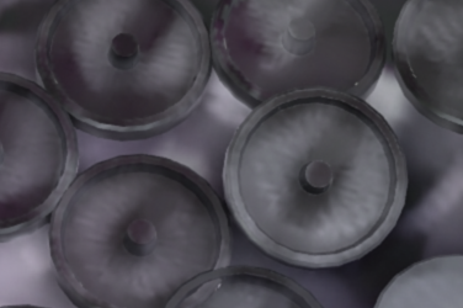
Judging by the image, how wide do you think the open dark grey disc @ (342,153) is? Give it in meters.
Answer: 0.034 m
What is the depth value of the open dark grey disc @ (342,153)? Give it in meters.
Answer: 0.520 m
